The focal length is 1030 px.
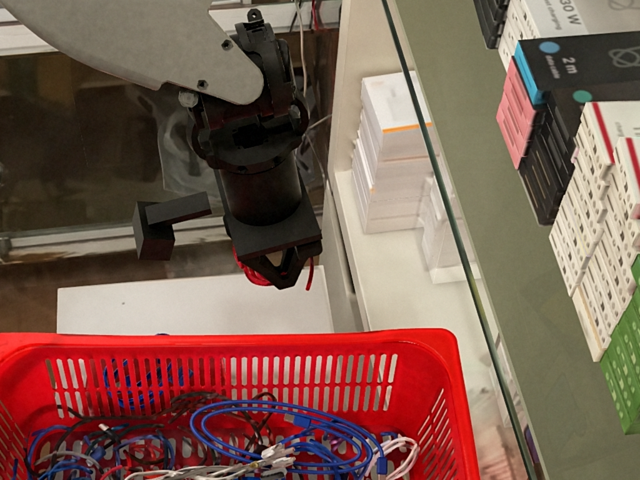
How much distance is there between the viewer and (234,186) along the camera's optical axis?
75.4 cm

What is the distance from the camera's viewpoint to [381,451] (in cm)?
91.3

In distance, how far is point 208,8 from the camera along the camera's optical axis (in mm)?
653

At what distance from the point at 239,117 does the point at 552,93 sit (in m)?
0.26

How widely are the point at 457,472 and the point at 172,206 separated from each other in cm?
31.7

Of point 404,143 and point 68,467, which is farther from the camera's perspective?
point 404,143

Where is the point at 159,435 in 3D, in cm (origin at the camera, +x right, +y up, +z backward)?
(-14.6, -17.8, -93.9)

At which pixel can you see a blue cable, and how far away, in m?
[294, 418], 0.916 m

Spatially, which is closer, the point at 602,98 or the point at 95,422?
the point at 602,98

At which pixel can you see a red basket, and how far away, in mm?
(28, 397), 914 mm

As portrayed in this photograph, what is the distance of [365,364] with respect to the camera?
916 millimetres

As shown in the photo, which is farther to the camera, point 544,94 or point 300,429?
point 300,429

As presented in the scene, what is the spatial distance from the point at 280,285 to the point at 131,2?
0.30 meters

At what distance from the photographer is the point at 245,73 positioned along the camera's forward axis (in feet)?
2.18

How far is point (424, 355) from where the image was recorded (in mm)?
899

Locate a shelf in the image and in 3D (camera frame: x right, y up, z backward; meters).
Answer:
(447, 62), at (0.121, 0.168, -0.977)

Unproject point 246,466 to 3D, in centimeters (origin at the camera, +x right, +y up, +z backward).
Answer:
(-6.3, -19.6, -89.3)

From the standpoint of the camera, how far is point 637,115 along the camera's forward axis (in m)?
0.75

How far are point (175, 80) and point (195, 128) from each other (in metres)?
0.06

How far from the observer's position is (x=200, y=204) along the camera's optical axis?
78.2cm
